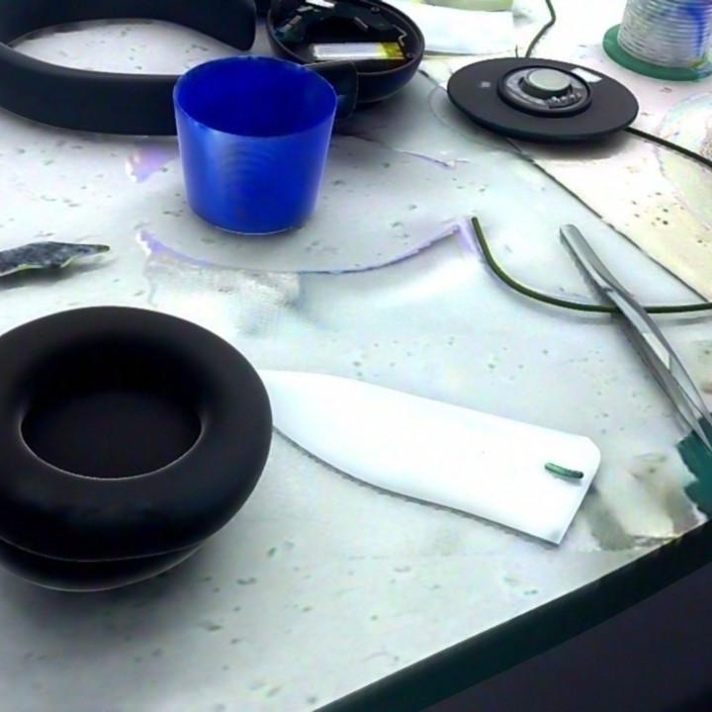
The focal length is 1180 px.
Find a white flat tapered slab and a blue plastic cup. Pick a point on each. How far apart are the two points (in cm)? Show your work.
White flat tapered slab: pixel (439, 445), depth: about 39.3 cm
Blue plastic cup: pixel (274, 104), depth: about 50.7 cm
Difference in the image plane: about 15.1 cm
Depth difference = 50.7 - 39.3 = 11.4 cm
Total distance = sqrt(difference in the image plane^2 + depth difference^2) = sqrt(15.1^2 + 11.4^2) = 18.9 cm
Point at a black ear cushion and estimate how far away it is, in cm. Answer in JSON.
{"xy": [176, 436], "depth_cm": 35.3}
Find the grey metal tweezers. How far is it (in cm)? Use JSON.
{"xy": [597, 274], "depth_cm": 47.6}
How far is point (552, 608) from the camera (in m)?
0.36
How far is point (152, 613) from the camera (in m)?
0.34
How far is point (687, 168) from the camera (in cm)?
55.1
